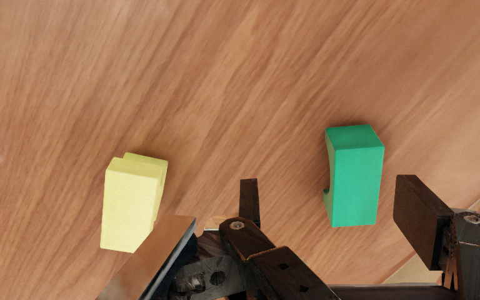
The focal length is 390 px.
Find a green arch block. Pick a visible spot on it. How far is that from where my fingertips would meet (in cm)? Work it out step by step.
Where the fingertips would meet: at (323, 192), depth ≈ 17.1 cm
Green arch block: at (355, 207), depth ≈ 24.8 cm
Ahead = object depth - fingertip depth = 24.8 - 17.1 = 7.7 cm
Right of the fingertips ≈ 3.7 cm
Down from the fingertips ≈ 1.8 cm
Distance = sqrt(ahead^2 + right^2 + down^2) = sqrt(7.7^2 + 3.7^2 + 1.8^2) = 8.7 cm
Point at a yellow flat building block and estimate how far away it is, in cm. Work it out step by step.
Position in the image: (130, 179)
Edges: (103, 201), (155, 210)
Size in pixels = sqrt((155 - 103)^2 + (210 - 201)^2) = 53 px
Actual size ≈ 3.0 cm
Depth = focal length * actual size / size in pixels = 390 * 3.0 / 53 = 22.1 cm
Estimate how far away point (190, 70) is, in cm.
23.1
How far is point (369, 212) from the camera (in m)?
0.25
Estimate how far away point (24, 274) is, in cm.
31.7
